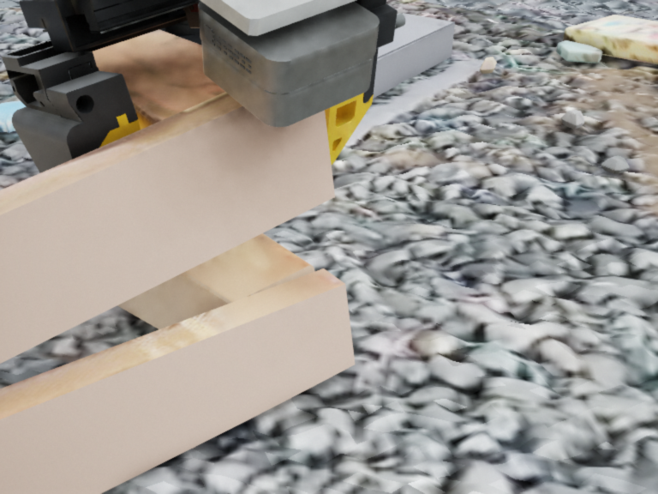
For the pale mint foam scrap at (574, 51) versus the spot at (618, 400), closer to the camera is the spot at (618, 400).
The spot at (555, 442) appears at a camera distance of 12.3 inches.
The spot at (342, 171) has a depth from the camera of 20.9 inches.
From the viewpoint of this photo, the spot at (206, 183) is 10.1 inches away.
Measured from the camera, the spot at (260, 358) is 12.0 inches away.
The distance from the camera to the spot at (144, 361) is 10.7 inches.
